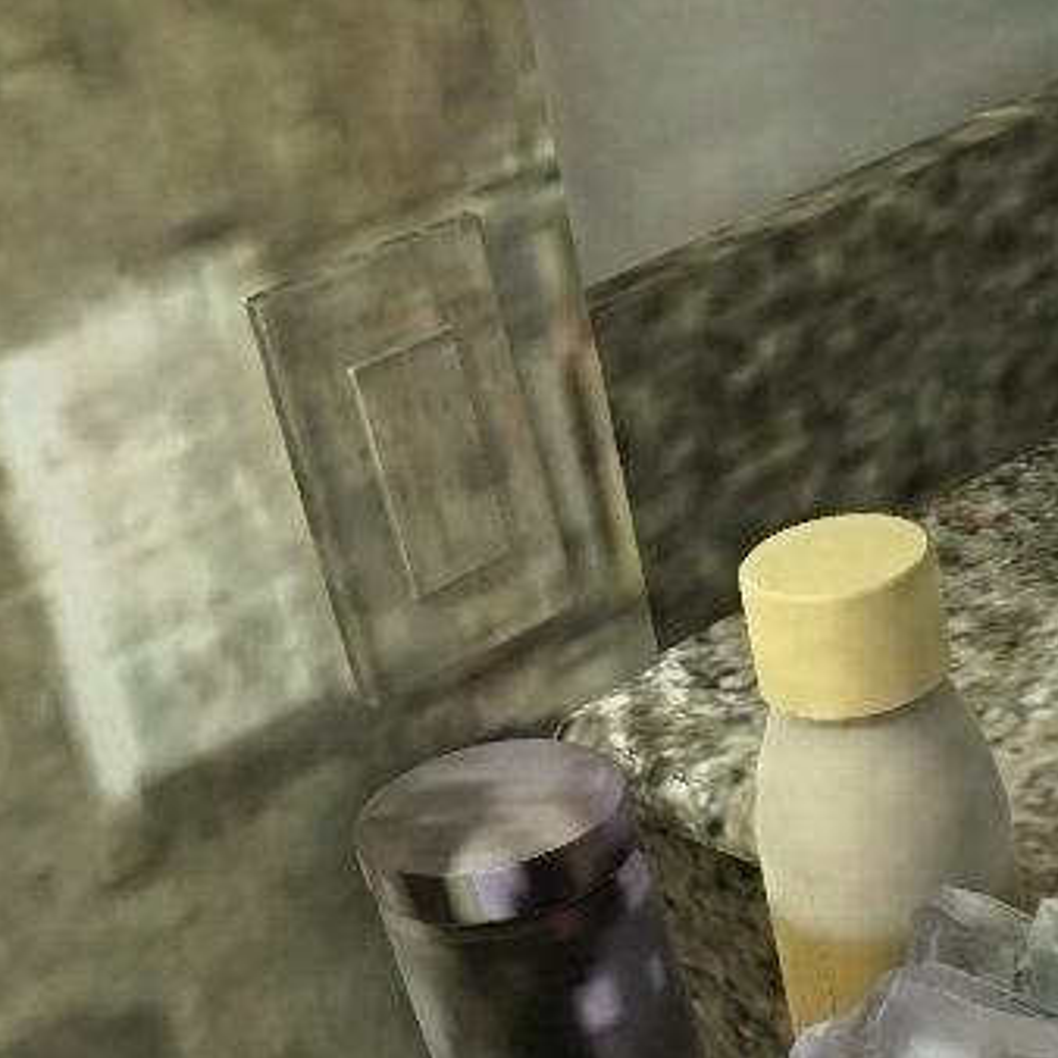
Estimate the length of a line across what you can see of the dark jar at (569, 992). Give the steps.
Actual size ≈ 6.8 cm
Opposite edges: (425, 1040), (678, 956)
Size in the image = sqrt((678 - 425)^2 + (1040 - 956)^2) = 267 px
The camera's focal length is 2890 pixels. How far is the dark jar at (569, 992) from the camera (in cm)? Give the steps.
Distance = focal length * actual size / size in the image = 2890 * 6.8 / 267 = 73.6 cm
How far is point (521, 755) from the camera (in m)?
0.752
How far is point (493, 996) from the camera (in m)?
0.724
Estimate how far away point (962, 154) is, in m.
0.875
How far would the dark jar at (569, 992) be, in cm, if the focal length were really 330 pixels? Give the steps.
Distance = focal length * actual size / size in the image = 330 * 6.8 / 267 = 8.4 cm
